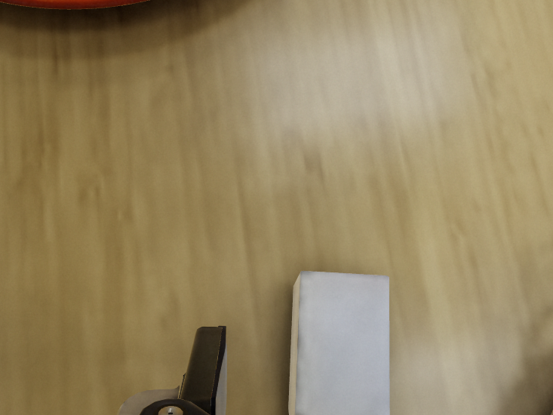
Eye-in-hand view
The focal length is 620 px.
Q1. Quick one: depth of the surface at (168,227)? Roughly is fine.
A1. 27 centimetres.

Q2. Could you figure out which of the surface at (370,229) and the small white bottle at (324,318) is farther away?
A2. The surface at (370,229).

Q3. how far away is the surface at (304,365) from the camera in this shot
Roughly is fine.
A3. 22 centimetres.

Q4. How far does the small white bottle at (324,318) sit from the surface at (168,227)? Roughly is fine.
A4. 8 centimetres.

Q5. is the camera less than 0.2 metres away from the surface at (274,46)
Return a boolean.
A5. False

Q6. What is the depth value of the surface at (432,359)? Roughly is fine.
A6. 26 centimetres.

